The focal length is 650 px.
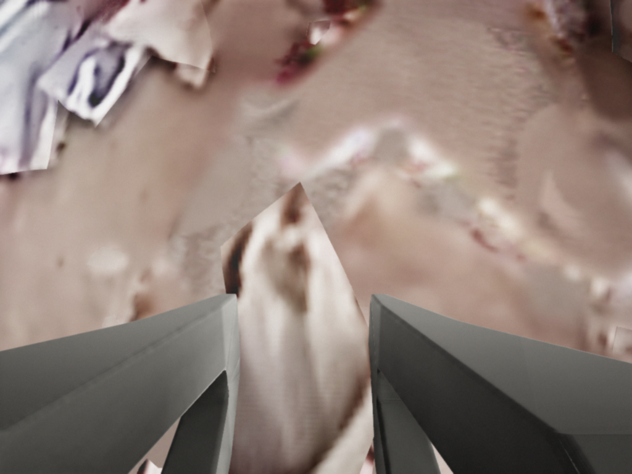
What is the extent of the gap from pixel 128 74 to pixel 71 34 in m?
0.03

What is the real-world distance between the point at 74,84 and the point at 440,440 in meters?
0.22

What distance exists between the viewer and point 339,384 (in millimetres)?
106

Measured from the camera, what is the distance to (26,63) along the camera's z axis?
0.799ft

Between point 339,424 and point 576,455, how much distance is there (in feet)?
0.24

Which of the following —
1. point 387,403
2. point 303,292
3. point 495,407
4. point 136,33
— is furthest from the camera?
point 136,33

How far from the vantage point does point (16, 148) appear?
0.24 metres

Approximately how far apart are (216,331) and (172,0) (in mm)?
179

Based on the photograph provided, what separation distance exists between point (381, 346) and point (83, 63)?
190mm

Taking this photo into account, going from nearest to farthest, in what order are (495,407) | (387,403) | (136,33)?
(495,407)
(387,403)
(136,33)

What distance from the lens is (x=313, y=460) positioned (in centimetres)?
9.7

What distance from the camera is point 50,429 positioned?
0.128 ft

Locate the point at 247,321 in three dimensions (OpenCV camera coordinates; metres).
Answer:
(-0.013, 0.016, 0.122)

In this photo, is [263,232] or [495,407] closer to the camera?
[495,407]

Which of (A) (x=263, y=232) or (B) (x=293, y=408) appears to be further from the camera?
(A) (x=263, y=232)

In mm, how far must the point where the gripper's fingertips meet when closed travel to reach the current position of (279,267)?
18

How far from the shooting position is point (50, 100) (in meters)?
0.24

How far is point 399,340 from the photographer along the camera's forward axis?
0.08 metres

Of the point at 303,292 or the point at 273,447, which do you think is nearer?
the point at 273,447

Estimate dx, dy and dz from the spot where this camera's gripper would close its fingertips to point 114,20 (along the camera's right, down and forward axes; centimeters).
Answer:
(-6.7, -9.0, 11.3)

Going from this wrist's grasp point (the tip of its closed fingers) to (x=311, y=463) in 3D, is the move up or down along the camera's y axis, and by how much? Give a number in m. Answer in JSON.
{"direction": "down", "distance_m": 0.018}

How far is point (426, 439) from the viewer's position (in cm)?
9.2

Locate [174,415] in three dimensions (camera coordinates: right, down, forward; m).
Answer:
(-0.014, 0.018, 0.067)

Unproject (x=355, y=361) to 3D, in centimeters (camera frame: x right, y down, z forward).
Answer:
(0.7, 2.1, 10.9)

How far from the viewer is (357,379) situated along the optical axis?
10.6 cm

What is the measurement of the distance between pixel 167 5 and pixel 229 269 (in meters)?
0.14

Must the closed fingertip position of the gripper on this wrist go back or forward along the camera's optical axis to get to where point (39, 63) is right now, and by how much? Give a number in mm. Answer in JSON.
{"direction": "forward", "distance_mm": 132}
